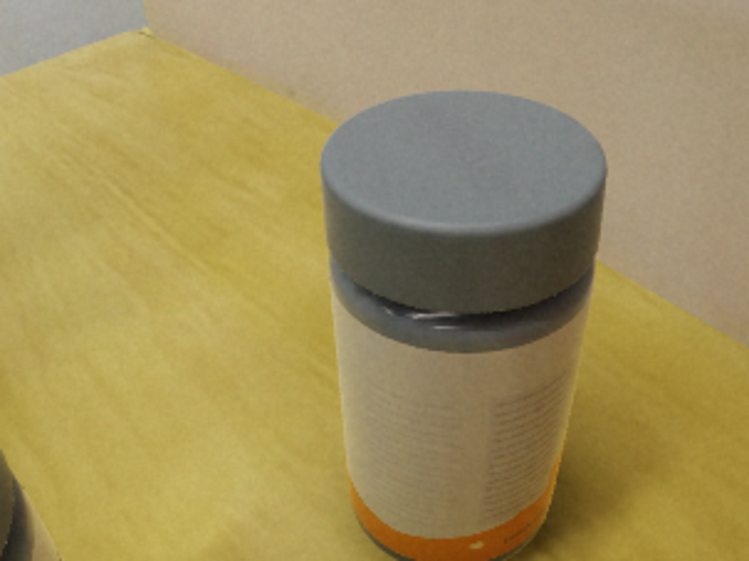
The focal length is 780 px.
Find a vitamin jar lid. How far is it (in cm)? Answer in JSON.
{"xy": [458, 196], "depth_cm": 11.8}
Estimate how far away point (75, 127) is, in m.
0.395
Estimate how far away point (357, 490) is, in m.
0.171
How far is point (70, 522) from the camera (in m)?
0.193
